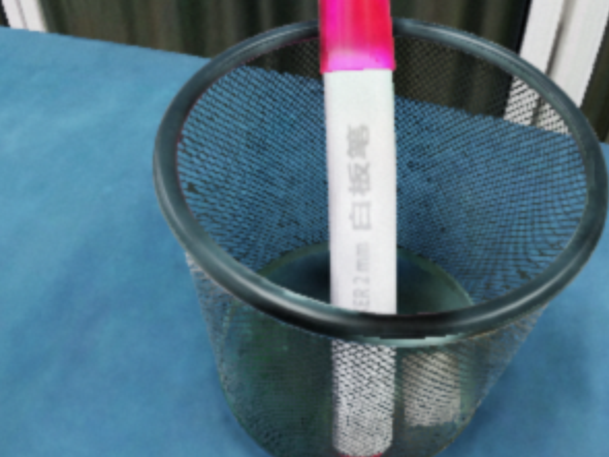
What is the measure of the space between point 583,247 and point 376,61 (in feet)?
0.199

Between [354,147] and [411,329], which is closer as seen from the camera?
[411,329]

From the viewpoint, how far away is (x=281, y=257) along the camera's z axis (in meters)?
0.193

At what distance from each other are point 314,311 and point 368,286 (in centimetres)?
5.3

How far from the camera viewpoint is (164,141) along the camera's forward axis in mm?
102

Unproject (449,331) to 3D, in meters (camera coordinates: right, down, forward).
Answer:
(0.020, 0.015, 0.077)

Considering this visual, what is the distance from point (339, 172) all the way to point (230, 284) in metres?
0.052

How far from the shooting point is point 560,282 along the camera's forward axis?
0.081 m

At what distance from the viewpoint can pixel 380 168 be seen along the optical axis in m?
0.124

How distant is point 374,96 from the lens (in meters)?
0.120

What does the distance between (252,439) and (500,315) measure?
0.327ft

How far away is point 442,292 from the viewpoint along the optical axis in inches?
7.41

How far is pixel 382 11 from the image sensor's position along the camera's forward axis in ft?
0.386

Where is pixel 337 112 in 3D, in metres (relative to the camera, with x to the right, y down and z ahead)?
(0.008, -0.026, 0.123)

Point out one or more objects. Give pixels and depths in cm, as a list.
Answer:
- black pen cup [296, 296]: 8.0 cm

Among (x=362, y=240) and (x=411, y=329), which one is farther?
(x=362, y=240)

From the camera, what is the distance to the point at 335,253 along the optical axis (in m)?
0.132
